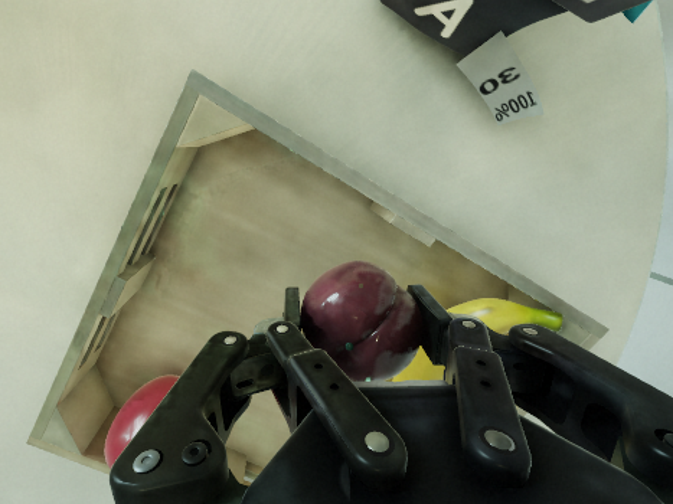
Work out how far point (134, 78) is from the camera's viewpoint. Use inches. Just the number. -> 7.7
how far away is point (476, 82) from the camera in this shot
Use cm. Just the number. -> 21.6
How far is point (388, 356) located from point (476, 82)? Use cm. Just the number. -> 17.9
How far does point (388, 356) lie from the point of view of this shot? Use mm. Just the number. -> 135
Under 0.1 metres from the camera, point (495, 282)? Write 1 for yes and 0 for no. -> 0
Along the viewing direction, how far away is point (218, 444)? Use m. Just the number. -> 0.071
